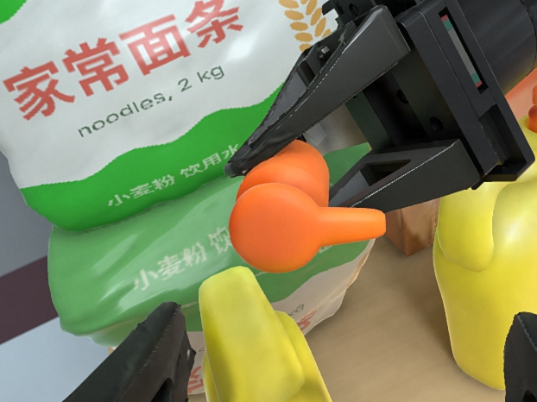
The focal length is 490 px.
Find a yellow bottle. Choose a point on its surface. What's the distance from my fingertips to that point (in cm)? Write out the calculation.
Where the fingertips would meet: pixel (345, 327), depth ≈ 10.2 cm
Yellow bottle: pixel (284, 379), depth ≈ 23.5 cm
Ahead = object depth - fingertip depth = 23.5 - 10.2 = 13.3 cm
Right of the fingertips ≈ -2.1 cm
Down from the fingertips ≈ 5.8 cm
Straight-line distance = √(ahead² + right² + down²) = √(13.3² + (-2.1)² + 5.8²) = 14.7 cm
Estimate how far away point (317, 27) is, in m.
0.346
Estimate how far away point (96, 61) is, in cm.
31.2
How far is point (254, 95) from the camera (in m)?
0.342
